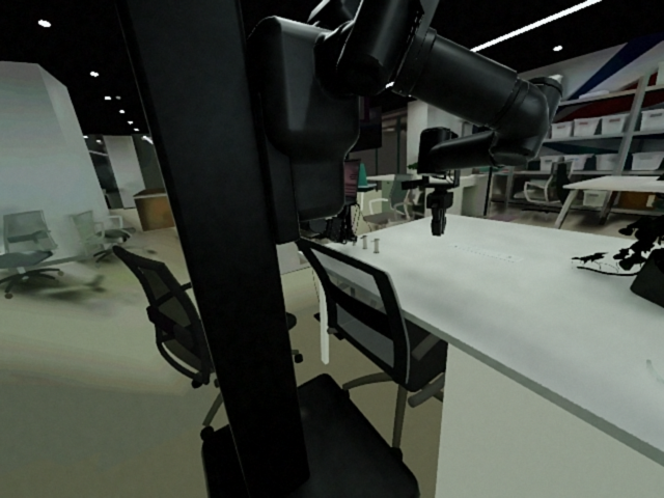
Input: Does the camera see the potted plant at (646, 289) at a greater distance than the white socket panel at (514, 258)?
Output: Nope.
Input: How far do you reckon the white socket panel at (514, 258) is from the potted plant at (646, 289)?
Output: Just about 354 millimeters.
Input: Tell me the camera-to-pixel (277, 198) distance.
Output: Approximately 527 millimeters.
